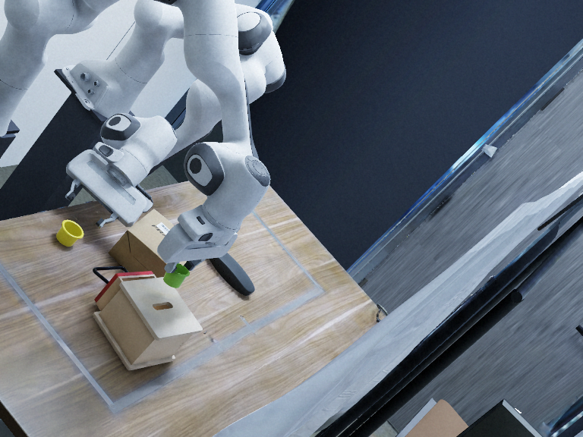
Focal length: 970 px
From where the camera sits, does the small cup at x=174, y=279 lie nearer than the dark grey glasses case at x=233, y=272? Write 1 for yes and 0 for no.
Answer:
1
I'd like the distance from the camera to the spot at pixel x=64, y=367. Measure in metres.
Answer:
1.88
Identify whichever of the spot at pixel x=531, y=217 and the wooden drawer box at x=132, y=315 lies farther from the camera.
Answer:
wooden drawer box at x=132, y=315
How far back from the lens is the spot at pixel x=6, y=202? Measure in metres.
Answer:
2.85
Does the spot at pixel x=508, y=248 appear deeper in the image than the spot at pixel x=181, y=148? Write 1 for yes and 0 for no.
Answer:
0
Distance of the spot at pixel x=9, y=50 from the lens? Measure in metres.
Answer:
2.15
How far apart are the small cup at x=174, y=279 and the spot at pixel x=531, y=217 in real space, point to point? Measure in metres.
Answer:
0.76
